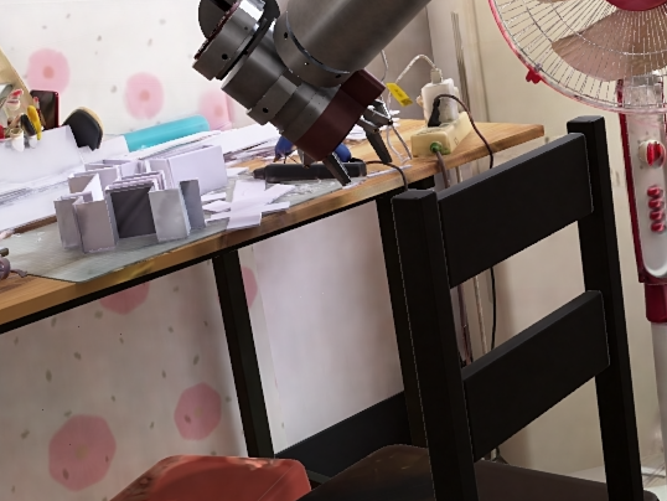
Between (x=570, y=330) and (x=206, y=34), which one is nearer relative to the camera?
(x=206, y=34)

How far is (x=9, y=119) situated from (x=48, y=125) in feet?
0.187

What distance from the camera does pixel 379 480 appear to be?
62.11 inches

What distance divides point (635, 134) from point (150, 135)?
763mm

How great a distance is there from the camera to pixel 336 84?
108.0cm

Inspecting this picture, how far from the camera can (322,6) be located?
1.012 meters

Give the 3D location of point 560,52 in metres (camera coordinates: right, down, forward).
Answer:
(0.307, -0.267, 1.809)

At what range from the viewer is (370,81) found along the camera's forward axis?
1088mm

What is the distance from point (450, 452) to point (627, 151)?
922mm

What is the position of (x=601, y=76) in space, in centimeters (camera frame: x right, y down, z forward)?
(37.2, -24.2, 185.4)

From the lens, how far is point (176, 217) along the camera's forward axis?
157.8 centimetres

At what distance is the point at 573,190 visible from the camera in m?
1.270

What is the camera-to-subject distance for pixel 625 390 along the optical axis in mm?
1357

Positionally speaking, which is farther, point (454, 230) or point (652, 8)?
point (652, 8)

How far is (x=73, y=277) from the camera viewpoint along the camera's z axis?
1489mm

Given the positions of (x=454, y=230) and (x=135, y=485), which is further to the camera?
(x=135, y=485)

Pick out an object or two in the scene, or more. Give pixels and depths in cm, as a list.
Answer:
- white model (119, 195): 160.5 cm
- electric fan (636, 40): 182.8 cm
- beige power strip (428, 134): 182.6 cm

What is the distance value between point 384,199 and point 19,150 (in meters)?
0.520
